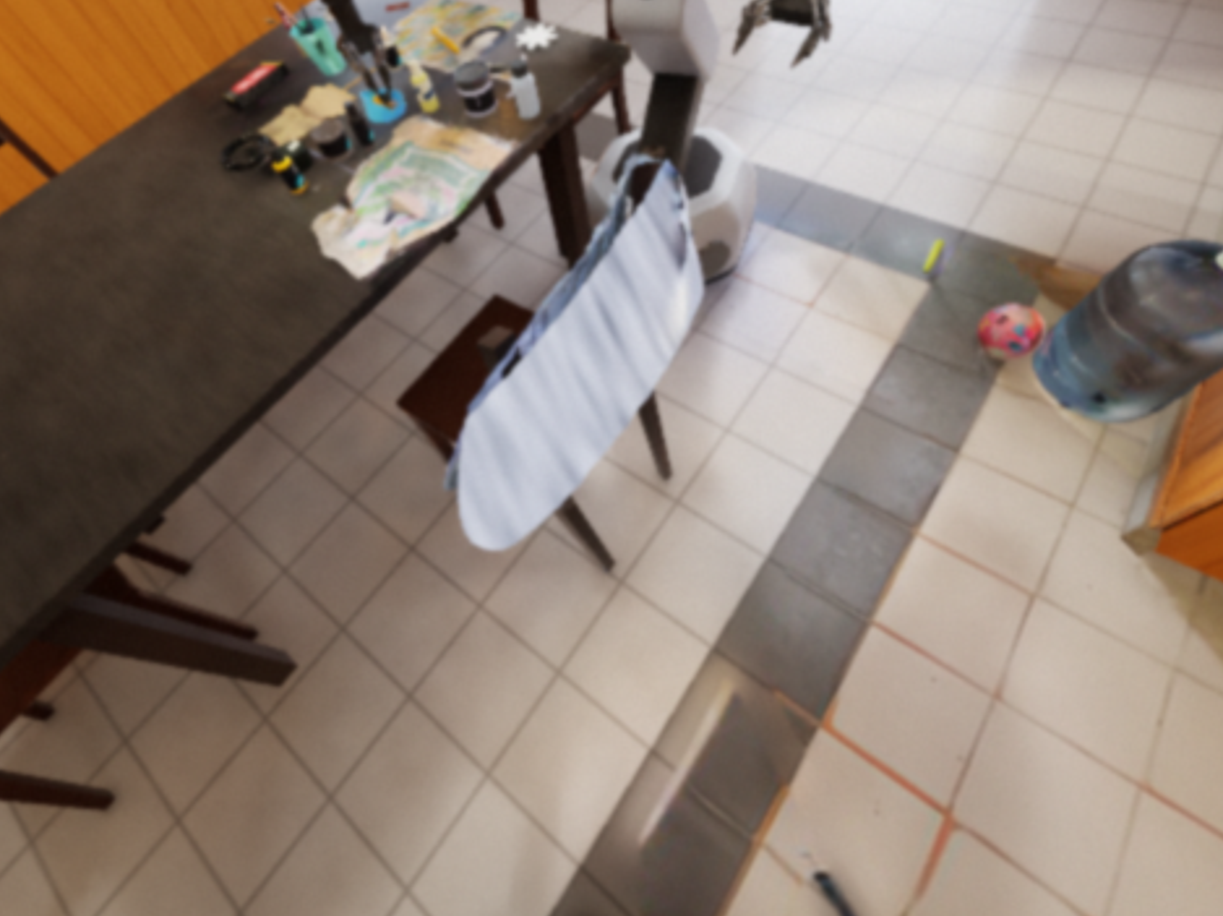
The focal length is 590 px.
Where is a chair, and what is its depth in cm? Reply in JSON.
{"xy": [9, 703], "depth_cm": 109.1}
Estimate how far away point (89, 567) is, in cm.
80.9
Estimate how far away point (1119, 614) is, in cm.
128.5
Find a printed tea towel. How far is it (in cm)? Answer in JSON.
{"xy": [402, 183], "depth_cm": 112.2}
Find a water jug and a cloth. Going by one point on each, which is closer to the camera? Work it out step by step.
Water jug: pixel (1174, 293), depth ≈ 122.4 cm
Cloth: pixel (611, 340), depth ≈ 81.1 cm
Depths: 81.1 < 122.4
Closer: cloth
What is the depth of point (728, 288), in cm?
191.4
